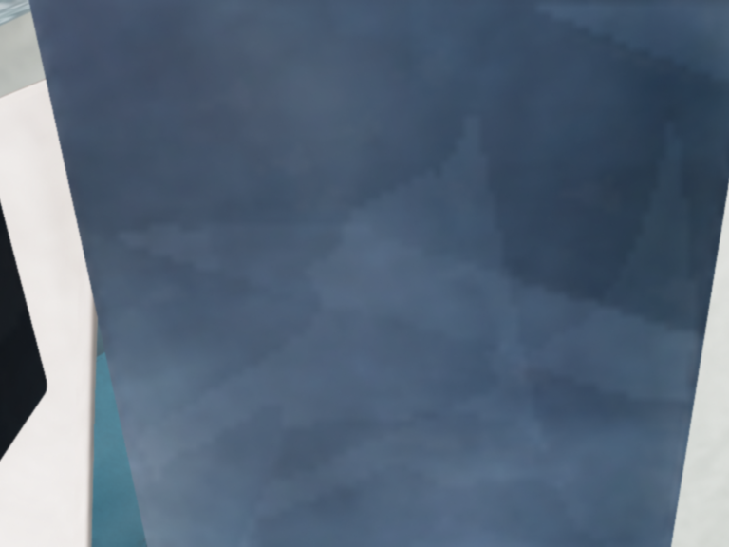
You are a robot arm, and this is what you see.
fingertips to the surface at (x=25, y=93) (cm) ... left: 4.0, then up: 1.4, then forward: 1.6
side offset from the jaws to the surface at (x=25, y=254) (cm) ... left: 4.3
the surface at (x=25, y=254) offset from the fingertips along pointing direction (cm) ... 1.6
